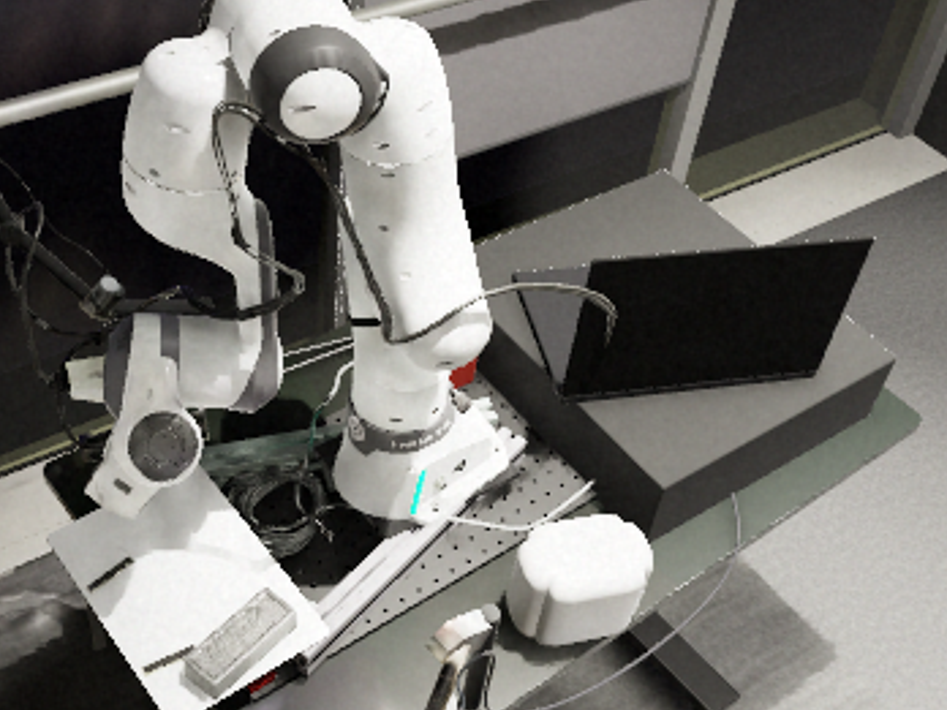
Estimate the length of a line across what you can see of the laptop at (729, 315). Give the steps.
Real size ≈ 39.4 cm
Opposite edges: (533, 336), (845, 303)
Size in pixels = √((845 − 533)² + (336 − 303)²) = 314 px
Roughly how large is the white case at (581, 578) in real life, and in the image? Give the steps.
Real size ≈ 16.7 cm
Opposite edges: (509, 591), (652, 567)
Size in pixels = √((652 − 509)² + (591 − 567)²) = 145 px
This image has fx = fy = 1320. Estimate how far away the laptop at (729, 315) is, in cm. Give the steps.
Distance from the camera = focal length × real size ÷ size in pixels = 1320 × 39.4 ÷ 314 = 165.6 cm
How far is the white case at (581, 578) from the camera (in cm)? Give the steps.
Distance from the camera = focal length × real size ÷ size in pixels = 1320 × 16.7 ÷ 145 = 152.0 cm
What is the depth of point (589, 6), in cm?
264.3
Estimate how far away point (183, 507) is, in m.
1.58
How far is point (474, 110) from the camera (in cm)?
264.7
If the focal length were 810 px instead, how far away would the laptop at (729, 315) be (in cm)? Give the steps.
Distance from the camera = focal length × real size ÷ size in pixels = 810 × 39.4 ÷ 314 = 101.6 cm
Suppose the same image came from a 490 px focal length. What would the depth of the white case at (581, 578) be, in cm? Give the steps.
Distance from the camera = focal length × real size ÷ size in pixels = 490 × 16.7 ÷ 145 = 56.4 cm
